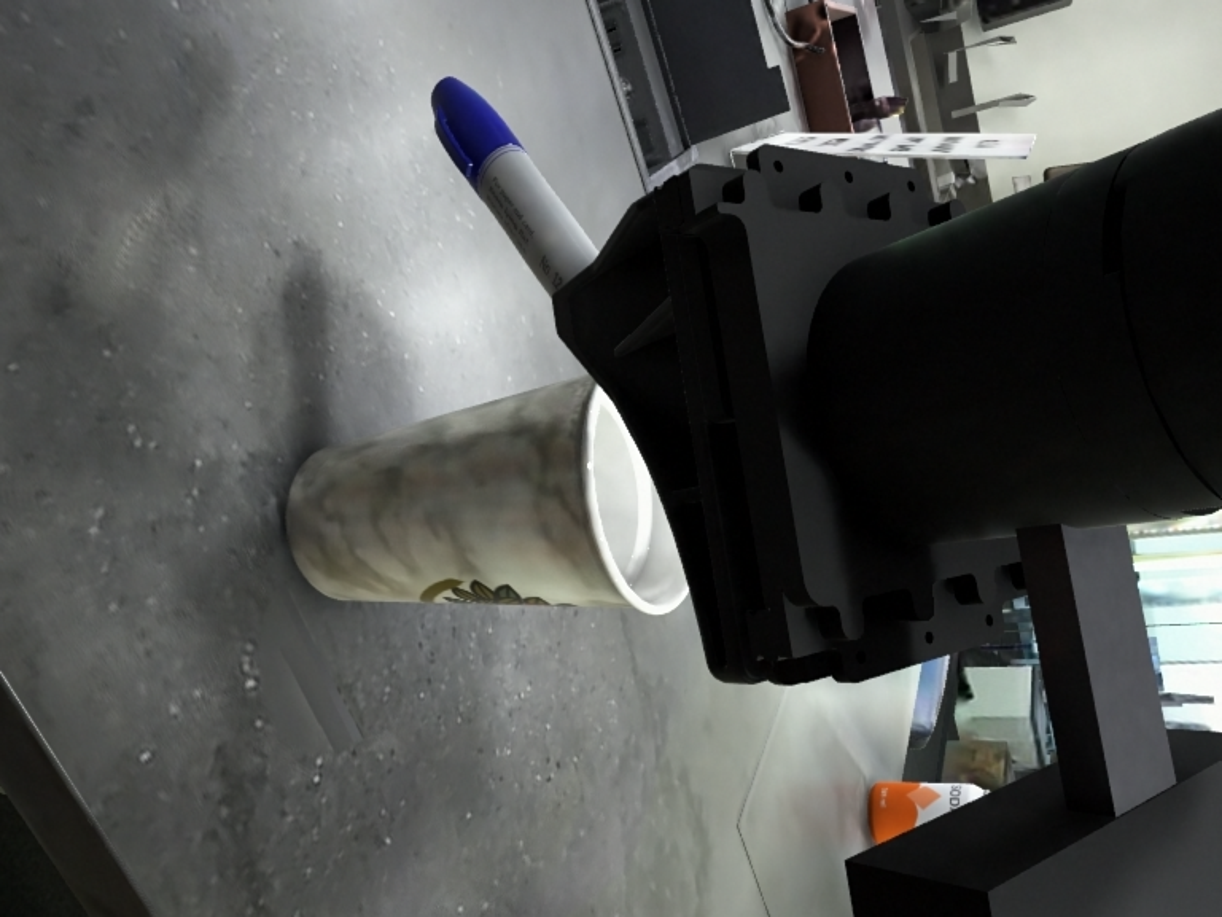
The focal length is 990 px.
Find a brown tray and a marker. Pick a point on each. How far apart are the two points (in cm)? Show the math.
Brown tray: pixel (832, 94), depth ~ 117.4 cm
Marker: pixel (508, 169), depth ~ 29.4 cm
Difference in the image plane ~ 45.5 cm
Depth difference = 117.4 - 29.4 = 88.0 cm
Distance = sqrt(difference in the image plane**2 + depth difference**2) = sqrt(45.5**2 + 88.0**2) = 99.1 cm
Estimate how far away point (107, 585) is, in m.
0.321
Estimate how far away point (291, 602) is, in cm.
38.9
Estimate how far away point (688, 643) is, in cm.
71.0
